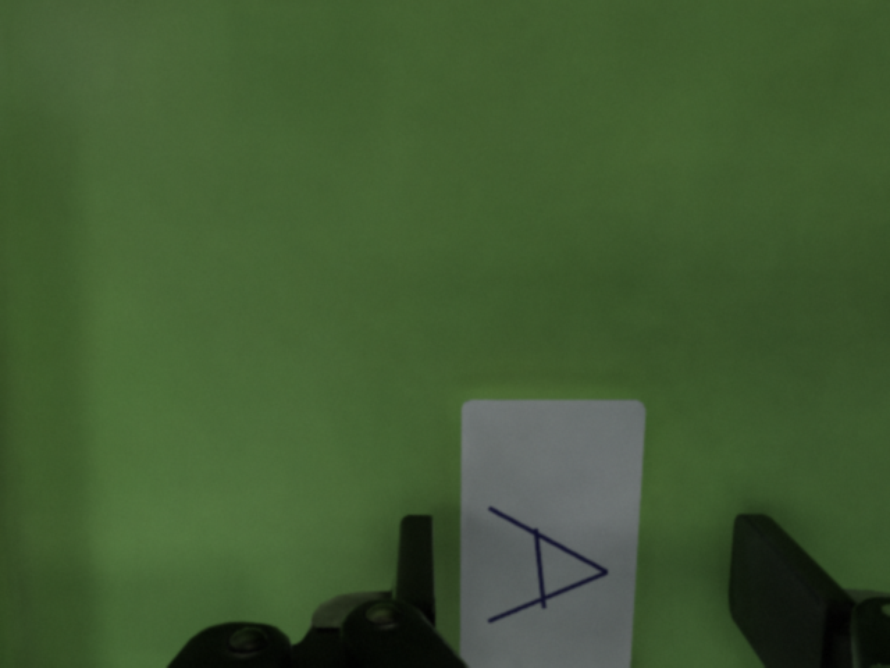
Q: What left-right and up-down translation of the end effector aligns it with point (156, 594), leaving depth alone?
A) 0.088 m to the right and 0.012 m down
B) 0.088 m to the left and 0.012 m down
A: B
Q: can u tell if point (157, 626) is left or right of gripper
A) right
B) left
A: B
Q: What's the left-right, up-down, front-back correction to get the jaws on point (104, 638)?
A) 0.099 m to the left, 0.022 m up and 0.005 m forward
B) 0.099 m to the right, 0.022 m down and 0.005 m forward
C) 0.099 m to the right, 0.022 m up and 0.005 m forward
D) 0.099 m to the left, 0.022 m down and 0.005 m forward
A: D
Q: What vertical jog, in the end effector's frame, puts the fingertips in line with point (157, 626)?
A: 0.020 m down
